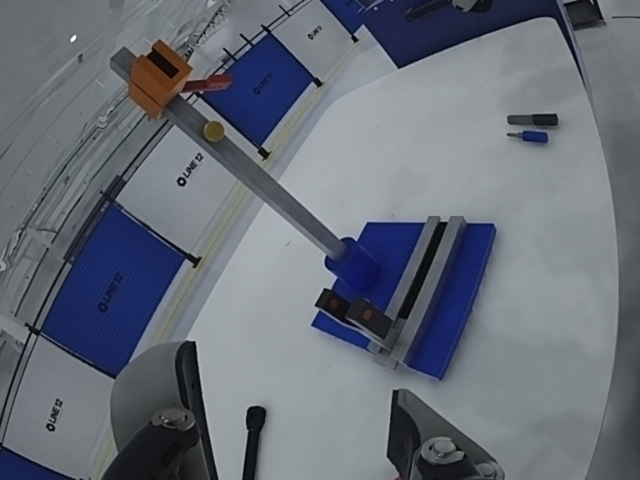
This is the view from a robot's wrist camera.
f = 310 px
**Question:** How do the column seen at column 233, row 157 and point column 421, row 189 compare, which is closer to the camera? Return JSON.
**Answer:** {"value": "column seen at column 233, row 157"}

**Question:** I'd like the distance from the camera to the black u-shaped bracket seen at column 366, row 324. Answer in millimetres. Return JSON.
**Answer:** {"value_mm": 174}

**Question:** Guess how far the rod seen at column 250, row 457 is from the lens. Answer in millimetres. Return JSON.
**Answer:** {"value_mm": 248}

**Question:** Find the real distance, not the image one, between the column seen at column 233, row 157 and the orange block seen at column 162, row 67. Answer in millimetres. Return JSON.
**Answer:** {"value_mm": 80}

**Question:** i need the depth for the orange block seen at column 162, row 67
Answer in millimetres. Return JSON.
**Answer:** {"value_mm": 149}

